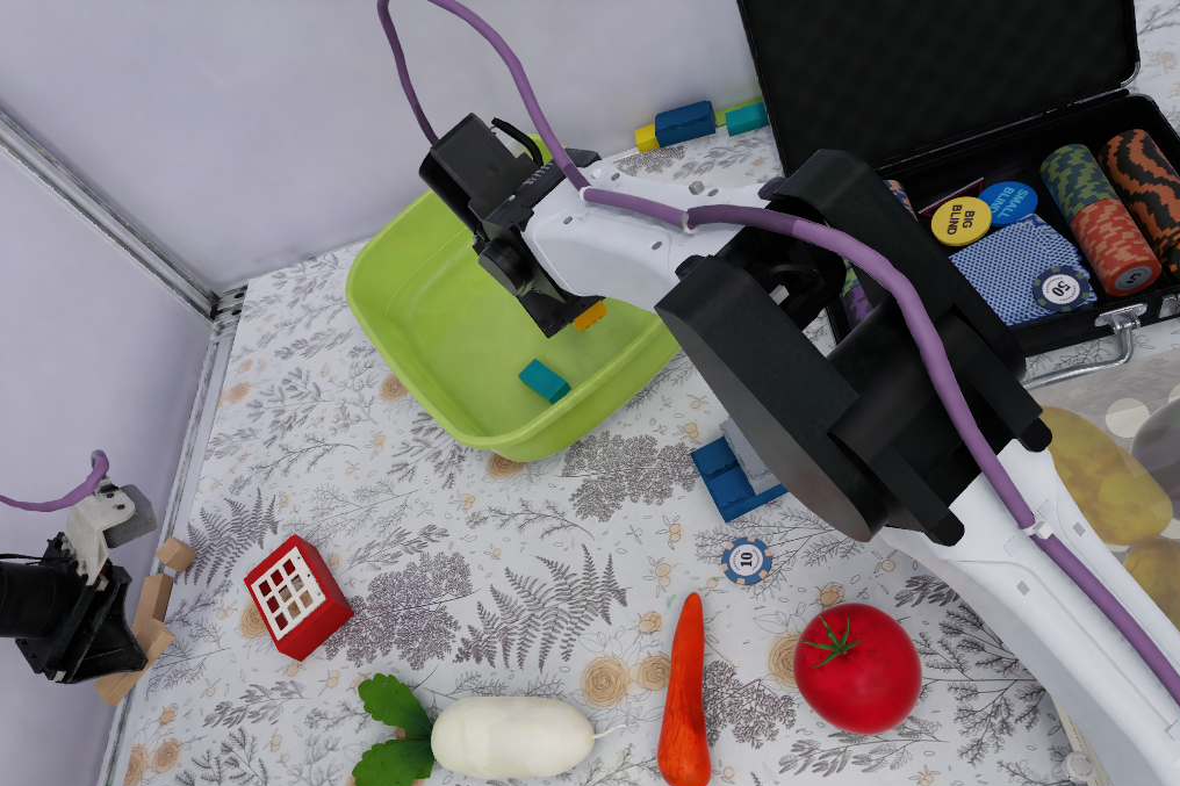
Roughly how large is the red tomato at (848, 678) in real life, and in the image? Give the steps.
Actual size: about 7.9 cm
Edges: (815, 712), (902, 625)
Size in pixels = sqrt((902 - 815)^2 + (712 - 625)^2) = 123 px
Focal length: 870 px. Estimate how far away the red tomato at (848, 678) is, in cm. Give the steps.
Distance from the camera = focal length * actual size / size in pixels = 870 * 7.9 / 123 = 55.9 cm
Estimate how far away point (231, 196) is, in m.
1.04
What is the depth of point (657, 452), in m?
0.76
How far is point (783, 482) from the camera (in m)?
0.37
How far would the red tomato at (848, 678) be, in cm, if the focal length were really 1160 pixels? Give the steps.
Distance from the camera = focal length * actual size / size in pixels = 1160 * 7.9 / 123 = 74.5 cm
